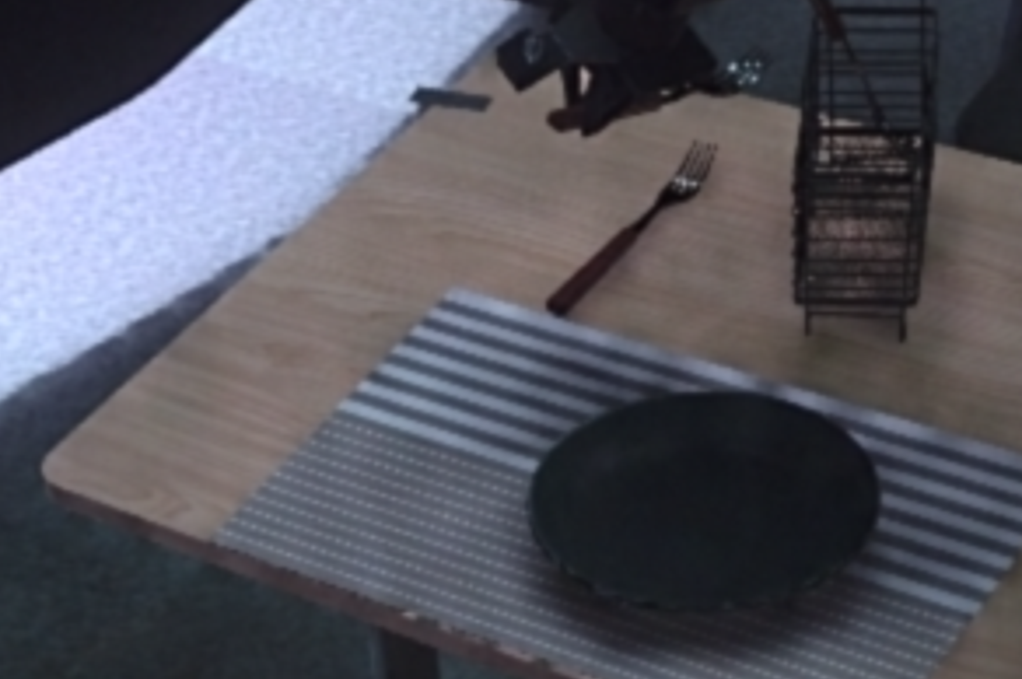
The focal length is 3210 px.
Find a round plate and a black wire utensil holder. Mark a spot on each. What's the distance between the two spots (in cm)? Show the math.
Round plate: at (785, 491), depth ≈ 197.4 cm
Black wire utensil holder: at (806, 162), depth ≈ 212.2 cm
Offset across the image ≈ 22.3 cm
Depth offset = 212.2 - 197.4 = 14.8 cm
Total distance = sqrt(offset across the image^2 + depth offset^2) = sqrt(22.3^2 + 14.8^2) = 26.8 cm
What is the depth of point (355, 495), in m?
2.038
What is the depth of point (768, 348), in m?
2.104
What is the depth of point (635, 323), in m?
2.143
